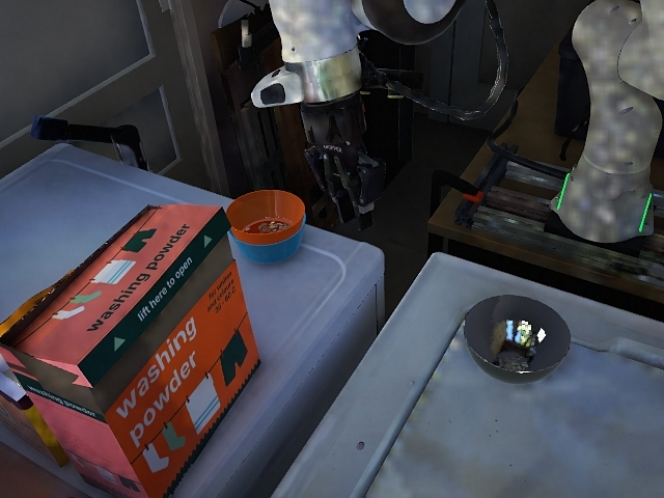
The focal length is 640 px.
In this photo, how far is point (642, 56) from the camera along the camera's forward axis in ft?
3.04

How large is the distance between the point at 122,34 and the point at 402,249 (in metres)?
1.22

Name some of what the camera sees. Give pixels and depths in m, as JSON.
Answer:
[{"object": "detergent box", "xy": [127, 377], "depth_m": 0.568}, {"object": "silver metal bowl", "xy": [507, 317], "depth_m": 0.802}, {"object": "orange bowl", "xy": [271, 210], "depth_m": 1.004}, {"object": "blue bowl", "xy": [270, 251], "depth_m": 0.922}]

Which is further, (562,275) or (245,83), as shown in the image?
(245,83)

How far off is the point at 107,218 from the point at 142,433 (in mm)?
545

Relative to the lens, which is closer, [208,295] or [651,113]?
[208,295]

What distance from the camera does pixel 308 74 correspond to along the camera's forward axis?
704 millimetres

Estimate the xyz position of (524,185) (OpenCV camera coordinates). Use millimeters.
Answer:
(415, -137, 1372)

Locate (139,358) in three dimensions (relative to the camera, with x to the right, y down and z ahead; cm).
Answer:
(-17.5, 10.0, 57.9)

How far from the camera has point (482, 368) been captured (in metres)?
0.73

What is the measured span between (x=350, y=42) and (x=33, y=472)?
1.883ft

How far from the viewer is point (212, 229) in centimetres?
64.1

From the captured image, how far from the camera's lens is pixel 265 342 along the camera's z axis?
83.6 cm

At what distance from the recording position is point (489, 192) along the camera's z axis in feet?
4.26

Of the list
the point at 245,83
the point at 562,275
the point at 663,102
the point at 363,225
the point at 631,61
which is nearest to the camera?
the point at 363,225

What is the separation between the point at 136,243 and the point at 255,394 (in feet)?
0.81

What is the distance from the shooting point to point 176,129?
1800 millimetres

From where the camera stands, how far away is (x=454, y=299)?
87.6 cm
